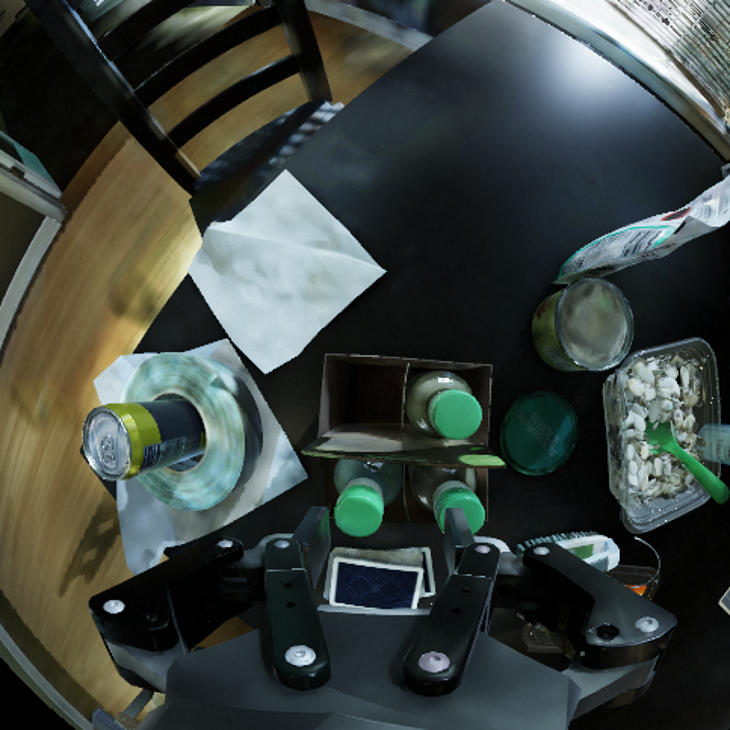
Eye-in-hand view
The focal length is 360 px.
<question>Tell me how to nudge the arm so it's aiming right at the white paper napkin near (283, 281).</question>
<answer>Left 11.2 centimeters / up 15.2 centimeters</answer>
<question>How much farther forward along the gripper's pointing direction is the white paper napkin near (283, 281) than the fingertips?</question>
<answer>18.8 centimeters</answer>
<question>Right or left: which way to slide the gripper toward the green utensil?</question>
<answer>Right</answer>
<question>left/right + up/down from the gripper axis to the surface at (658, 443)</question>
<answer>Right 27.6 centimeters / down 2.1 centimeters</answer>
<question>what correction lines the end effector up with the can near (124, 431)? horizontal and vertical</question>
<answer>Left 18.1 centimeters / up 2.1 centimeters</answer>
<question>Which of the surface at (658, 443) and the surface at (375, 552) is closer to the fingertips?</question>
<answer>The surface at (375, 552)</answer>
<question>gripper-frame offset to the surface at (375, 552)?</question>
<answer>Left 1.9 centimeters / down 11.9 centimeters / forward 17.7 centimeters</answer>
